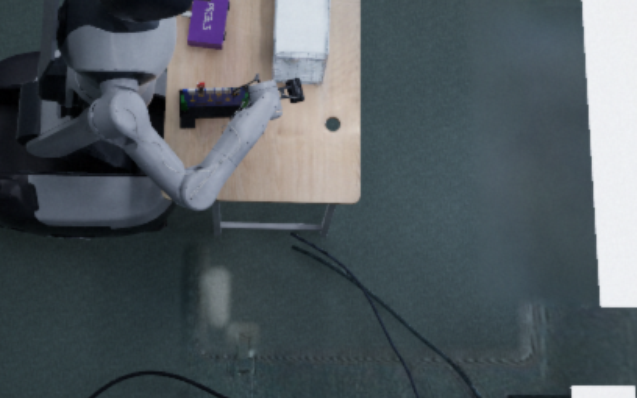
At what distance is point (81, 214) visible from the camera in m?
3.893

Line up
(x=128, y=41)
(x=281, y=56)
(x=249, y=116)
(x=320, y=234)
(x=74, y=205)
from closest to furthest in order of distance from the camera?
(x=128, y=41)
(x=249, y=116)
(x=281, y=56)
(x=74, y=205)
(x=320, y=234)

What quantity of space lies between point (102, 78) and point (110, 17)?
17.9cm

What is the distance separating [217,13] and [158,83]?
1.440 feet

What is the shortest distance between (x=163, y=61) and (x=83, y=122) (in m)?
0.549

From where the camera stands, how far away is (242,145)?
3167 mm

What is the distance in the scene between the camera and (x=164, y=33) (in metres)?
3.060

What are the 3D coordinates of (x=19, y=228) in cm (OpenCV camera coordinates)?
(-99.4, 9.8, 398.8)

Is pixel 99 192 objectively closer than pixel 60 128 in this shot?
No

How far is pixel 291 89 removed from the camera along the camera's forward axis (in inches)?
132.98

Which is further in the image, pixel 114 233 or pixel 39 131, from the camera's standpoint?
pixel 114 233

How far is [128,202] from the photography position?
3908 mm

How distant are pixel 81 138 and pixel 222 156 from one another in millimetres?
685

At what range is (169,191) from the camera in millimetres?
3113

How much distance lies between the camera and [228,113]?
3654mm

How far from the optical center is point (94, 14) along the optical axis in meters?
2.933

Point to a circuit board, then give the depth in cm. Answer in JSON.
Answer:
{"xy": [222, 94], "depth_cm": 354.0}

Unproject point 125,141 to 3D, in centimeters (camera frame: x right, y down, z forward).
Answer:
(-49.7, -14.9, 308.5)
